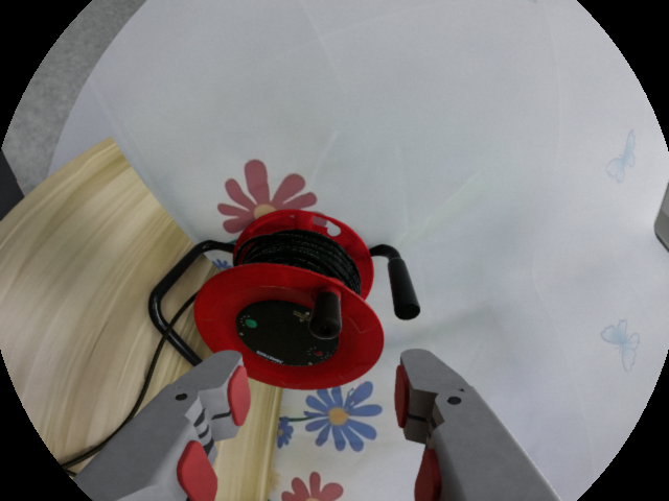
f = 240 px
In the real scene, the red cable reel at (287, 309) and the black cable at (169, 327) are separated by 17.0 centimeters, point to point.
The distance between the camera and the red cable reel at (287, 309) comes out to 25.3 centimeters.
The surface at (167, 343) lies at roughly 27.4 centimeters from the camera.
